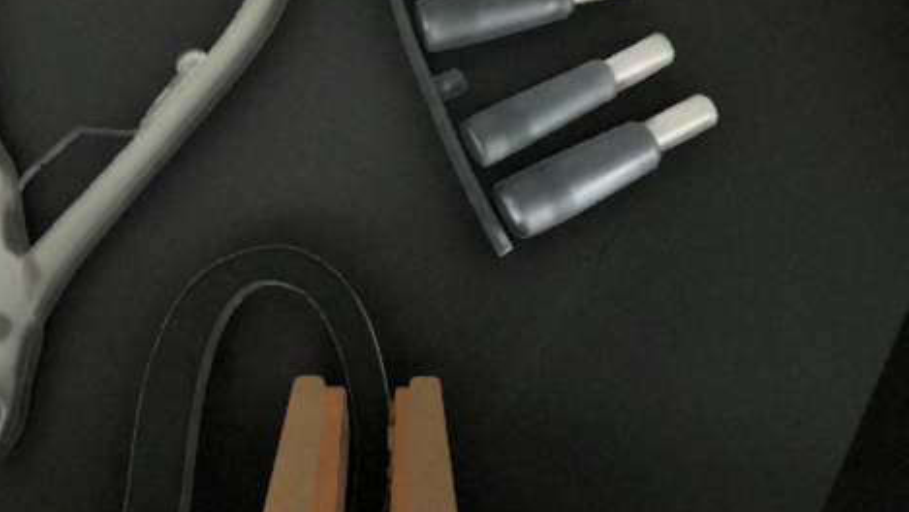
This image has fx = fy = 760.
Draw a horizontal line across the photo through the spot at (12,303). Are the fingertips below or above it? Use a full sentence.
The fingertips appear below the spot at (12,303) in the photo.
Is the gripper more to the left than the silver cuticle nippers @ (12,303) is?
no
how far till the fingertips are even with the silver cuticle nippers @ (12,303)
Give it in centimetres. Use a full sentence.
For the fingertips to be even with the silver cuticle nippers @ (12,303), the arm must advance 1.9 centimetres.
